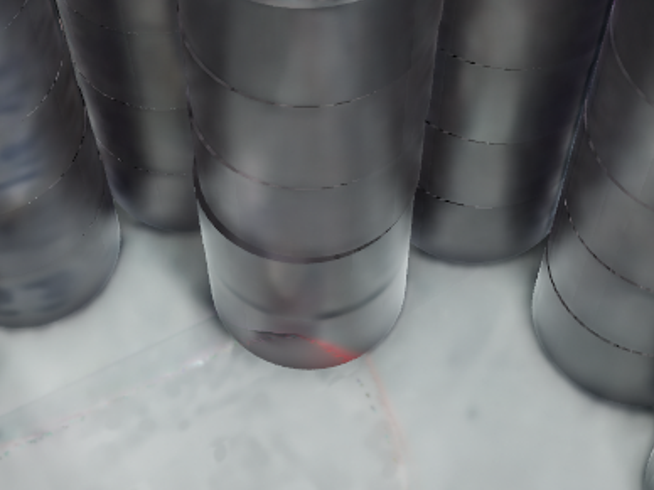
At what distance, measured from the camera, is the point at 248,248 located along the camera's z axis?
44.3cm

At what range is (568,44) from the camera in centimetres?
42.2

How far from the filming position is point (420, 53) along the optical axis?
37.6 centimetres

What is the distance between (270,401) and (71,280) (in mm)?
86

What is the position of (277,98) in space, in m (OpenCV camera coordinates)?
(-0.013, -0.039, 0.370)

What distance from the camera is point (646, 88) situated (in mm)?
372

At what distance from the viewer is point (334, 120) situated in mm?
377

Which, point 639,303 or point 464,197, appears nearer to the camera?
point 639,303

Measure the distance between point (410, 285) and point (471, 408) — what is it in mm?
54

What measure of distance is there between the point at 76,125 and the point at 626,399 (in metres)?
0.22

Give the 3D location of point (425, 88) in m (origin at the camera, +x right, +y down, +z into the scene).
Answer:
(0.028, -0.045, 0.400)

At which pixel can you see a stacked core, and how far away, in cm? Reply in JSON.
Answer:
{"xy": [277, 228], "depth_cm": 42.7}

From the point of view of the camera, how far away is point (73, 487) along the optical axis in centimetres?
48.9

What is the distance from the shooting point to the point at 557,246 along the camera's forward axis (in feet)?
1.55

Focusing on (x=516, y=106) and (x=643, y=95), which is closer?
(x=643, y=95)

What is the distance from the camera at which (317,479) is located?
1.611ft

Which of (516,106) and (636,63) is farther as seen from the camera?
(516,106)

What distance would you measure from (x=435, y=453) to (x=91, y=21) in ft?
0.64
